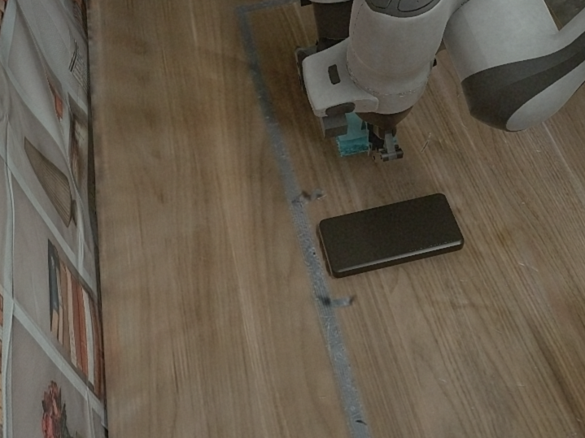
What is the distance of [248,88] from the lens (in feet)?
3.505

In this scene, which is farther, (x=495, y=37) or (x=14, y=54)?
(x=14, y=54)

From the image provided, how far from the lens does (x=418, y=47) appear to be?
0.616 m

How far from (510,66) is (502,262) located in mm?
320

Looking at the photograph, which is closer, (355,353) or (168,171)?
(355,353)

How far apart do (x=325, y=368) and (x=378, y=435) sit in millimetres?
95

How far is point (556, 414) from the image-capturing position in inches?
28.90

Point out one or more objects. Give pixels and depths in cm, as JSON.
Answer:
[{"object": "black rectangular slab", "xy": [405, 238], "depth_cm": 86.1}]

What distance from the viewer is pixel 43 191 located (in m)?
0.819

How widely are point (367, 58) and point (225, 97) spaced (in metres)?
0.450

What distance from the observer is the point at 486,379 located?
76.3 cm

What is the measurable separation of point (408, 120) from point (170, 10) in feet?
1.574

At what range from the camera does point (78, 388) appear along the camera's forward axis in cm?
73.4

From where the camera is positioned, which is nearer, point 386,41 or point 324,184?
point 386,41

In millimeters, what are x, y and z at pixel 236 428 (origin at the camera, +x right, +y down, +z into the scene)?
(-61, 229, 760)

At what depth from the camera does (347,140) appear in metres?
0.917

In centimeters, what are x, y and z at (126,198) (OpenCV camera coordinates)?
(-22.9, -2.8, 96.5)

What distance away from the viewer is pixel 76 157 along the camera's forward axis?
3.410 feet
